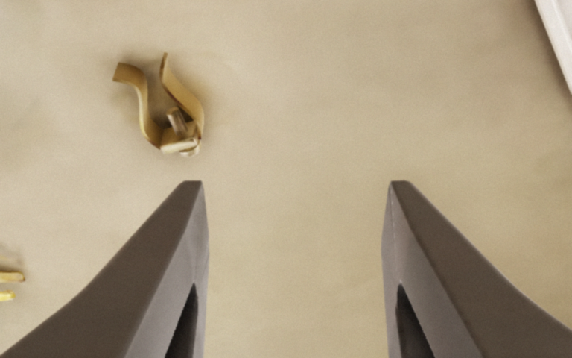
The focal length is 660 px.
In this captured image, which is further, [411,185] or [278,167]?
[278,167]

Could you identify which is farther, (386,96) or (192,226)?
(386,96)

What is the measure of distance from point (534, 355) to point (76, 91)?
0.105 m

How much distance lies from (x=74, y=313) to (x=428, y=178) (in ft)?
0.329

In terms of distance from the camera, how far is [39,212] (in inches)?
6.10

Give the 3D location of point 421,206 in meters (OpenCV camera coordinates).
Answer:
(0.017, 0.003, 0.085)

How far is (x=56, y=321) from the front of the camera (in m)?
0.059

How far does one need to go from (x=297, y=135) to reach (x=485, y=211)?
49 millimetres

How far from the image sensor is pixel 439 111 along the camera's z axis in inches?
5.28

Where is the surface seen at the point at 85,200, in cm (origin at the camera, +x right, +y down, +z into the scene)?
(-4.6, 0.5, 15.2)

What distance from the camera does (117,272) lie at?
0.223 ft

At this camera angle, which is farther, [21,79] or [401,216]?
[21,79]

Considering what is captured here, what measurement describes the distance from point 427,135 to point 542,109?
0.023 m

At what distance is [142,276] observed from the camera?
0.067 metres

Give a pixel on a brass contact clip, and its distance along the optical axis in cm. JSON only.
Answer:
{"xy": [171, 139], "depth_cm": 13.4}

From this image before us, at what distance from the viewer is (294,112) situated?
5.30 inches

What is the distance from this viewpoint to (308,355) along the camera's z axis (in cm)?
19.2

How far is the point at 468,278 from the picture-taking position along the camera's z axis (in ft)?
0.219
